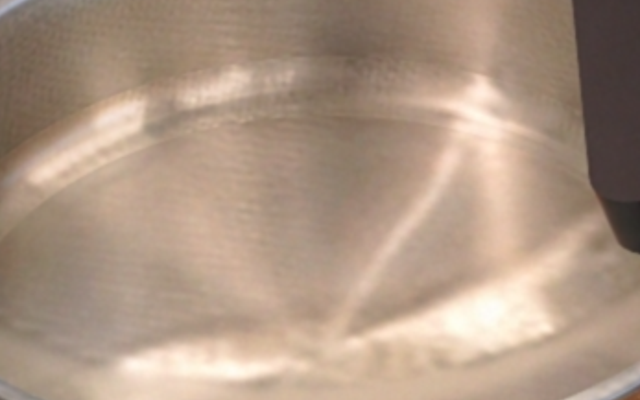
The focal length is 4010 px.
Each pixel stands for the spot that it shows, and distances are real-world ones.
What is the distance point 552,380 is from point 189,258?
1.73 inches

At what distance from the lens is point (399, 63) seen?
457 mm

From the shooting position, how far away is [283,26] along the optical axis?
455mm

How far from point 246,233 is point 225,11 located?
2.7 cm

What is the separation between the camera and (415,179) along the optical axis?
44.9cm

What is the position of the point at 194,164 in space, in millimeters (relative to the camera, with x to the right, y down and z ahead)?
(-14, -4, 451)

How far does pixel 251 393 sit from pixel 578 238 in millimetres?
43

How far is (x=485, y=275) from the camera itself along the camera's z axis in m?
0.436

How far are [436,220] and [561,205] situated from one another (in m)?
0.014

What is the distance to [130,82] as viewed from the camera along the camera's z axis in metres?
0.453

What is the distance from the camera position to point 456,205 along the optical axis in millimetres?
445

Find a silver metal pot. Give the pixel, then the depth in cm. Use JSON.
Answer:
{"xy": [218, 305], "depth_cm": 43.3}

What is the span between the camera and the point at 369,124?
456mm

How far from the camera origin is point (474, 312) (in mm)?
431

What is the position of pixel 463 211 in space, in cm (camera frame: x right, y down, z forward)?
(1.6, 0.1, 44.4)
